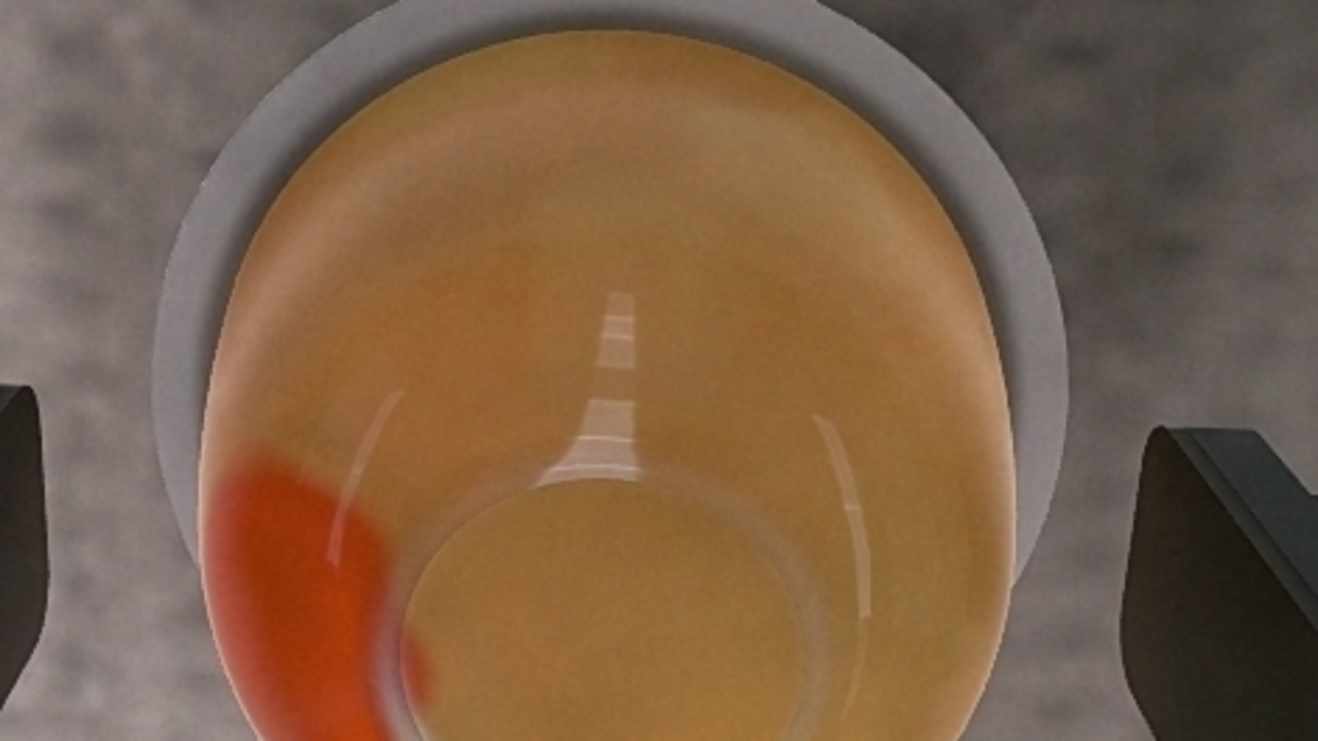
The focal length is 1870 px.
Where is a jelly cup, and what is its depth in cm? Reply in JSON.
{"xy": [759, 289], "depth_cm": 13.5}
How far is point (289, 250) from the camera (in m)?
0.155
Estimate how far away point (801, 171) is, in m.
0.149
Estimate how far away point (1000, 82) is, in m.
0.171
